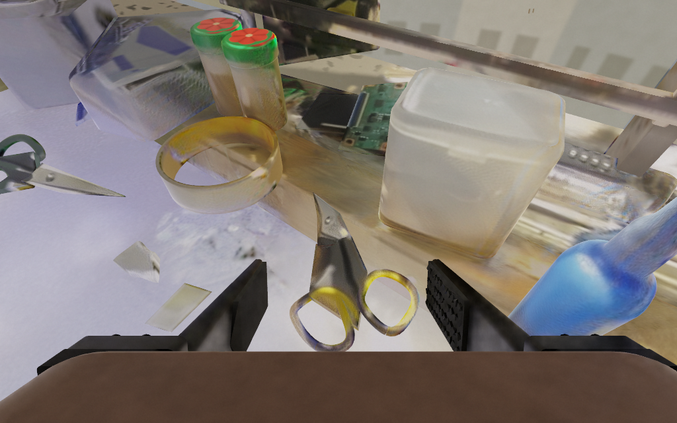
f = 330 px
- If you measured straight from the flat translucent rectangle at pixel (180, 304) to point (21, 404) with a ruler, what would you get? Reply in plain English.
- Close to 13.4 cm.
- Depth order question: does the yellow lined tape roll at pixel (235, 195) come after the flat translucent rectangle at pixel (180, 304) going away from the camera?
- Yes.
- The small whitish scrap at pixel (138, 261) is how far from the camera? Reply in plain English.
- Around 19.2 cm.
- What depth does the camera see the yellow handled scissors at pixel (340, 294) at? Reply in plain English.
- The yellow handled scissors at pixel (340, 294) sits about 17.4 cm away.
